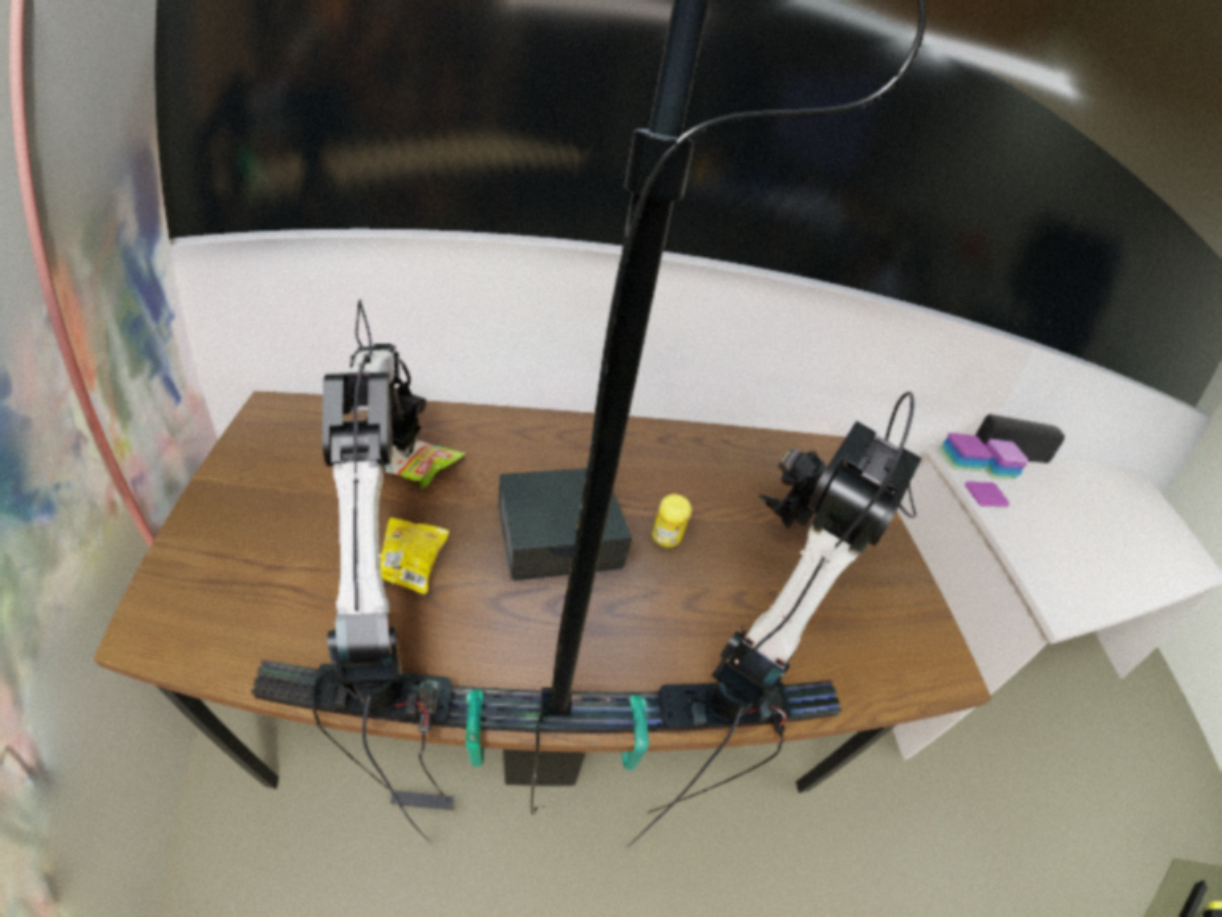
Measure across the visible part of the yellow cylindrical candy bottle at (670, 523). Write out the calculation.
True size ~ 10.2 cm
Opposite edges: (663, 546), (680, 495)
Size in pixels = sqrt((680 - 663)**2 + (546 - 495)**2) = 54 px
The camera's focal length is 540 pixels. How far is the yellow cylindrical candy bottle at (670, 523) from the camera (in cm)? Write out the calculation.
Depth = focal length * true size / size in pixels = 540 * 10.2 / 54 = 102.0 cm
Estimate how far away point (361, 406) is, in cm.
69.5
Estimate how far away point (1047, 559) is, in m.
1.134
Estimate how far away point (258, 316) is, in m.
1.138
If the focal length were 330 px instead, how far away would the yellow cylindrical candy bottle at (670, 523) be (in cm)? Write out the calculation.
Depth = focal length * true size / size in pixels = 330 * 10.2 / 54 = 62.3 cm
